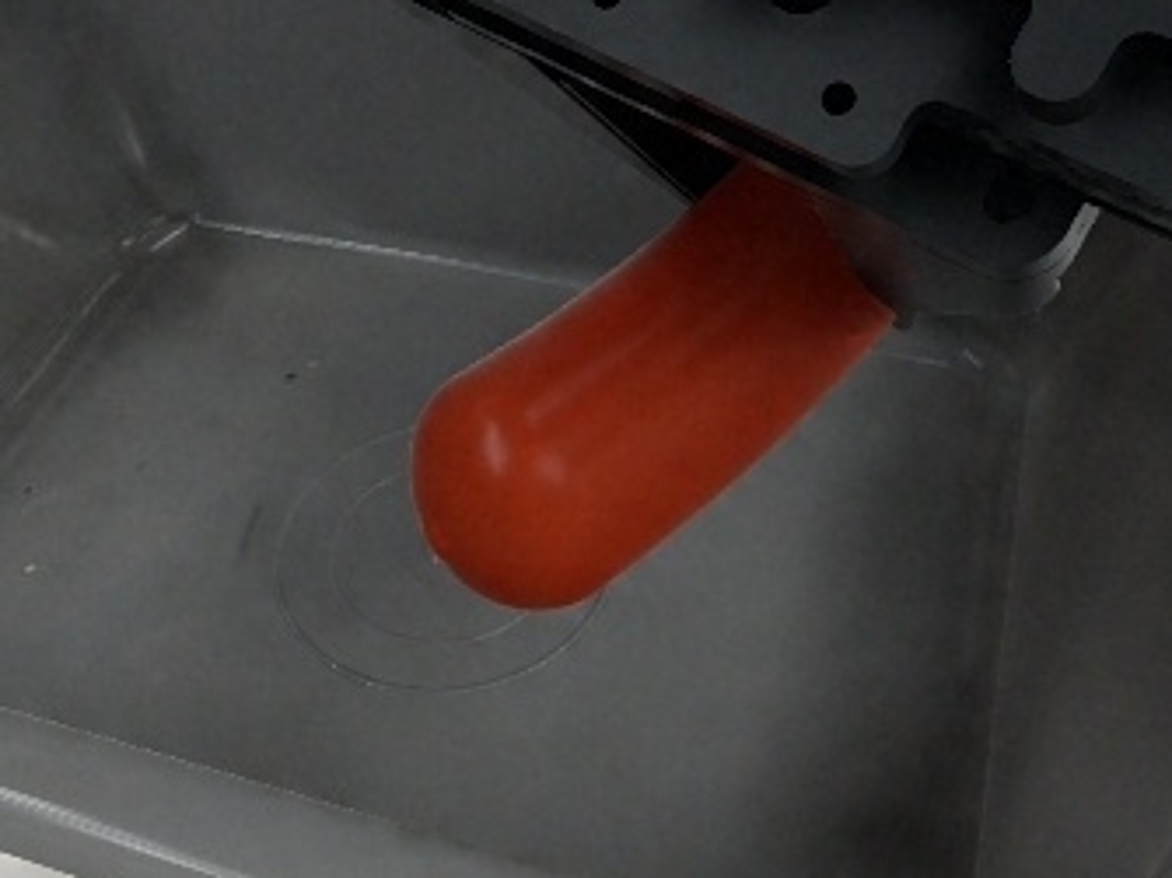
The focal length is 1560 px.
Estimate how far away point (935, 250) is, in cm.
12.0
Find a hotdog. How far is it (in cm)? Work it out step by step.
Position in the image: (743, 348)
Endpoints: (567, 302), (713, 498)
Apparent span = √((713 - 567)² + (498 - 302)²) = 244 px
Actual span ≈ 2.6 cm
Depth = focal length · actual span / apparent span = 1560 · 2.6 / 244 = 16.6 cm
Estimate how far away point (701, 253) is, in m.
0.169
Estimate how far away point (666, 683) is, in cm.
23.9
